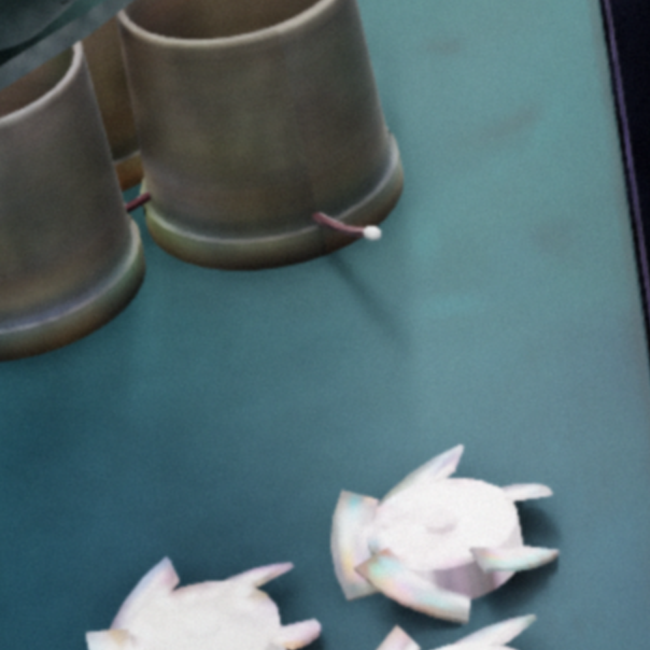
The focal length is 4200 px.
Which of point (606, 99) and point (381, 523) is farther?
point (606, 99)

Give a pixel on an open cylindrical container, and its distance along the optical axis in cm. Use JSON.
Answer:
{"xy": [279, 45], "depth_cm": 97.6}

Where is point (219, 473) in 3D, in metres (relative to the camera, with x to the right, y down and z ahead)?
(-0.023, 0.033, 0.936)

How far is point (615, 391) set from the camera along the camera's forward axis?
36.88 inches

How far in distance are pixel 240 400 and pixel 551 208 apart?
9.8 cm

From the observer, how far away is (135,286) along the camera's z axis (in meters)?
1.002

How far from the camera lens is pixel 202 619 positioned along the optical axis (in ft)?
2.866

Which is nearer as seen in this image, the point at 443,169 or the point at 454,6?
the point at 443,169

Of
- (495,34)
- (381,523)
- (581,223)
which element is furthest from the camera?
(495,34)

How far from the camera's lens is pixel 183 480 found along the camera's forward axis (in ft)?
3.069

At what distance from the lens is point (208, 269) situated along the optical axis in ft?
3.305

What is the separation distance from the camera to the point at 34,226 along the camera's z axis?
38.35 inches

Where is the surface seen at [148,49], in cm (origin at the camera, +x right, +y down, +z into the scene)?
(-4.1, -6.5, 98.3)

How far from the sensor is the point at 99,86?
1031mm

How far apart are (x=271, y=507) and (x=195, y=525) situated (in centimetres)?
1.7

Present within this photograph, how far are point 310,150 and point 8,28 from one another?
0.795 feet

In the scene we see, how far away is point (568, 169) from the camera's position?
40.09 inches

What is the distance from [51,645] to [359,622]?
6.6 cm
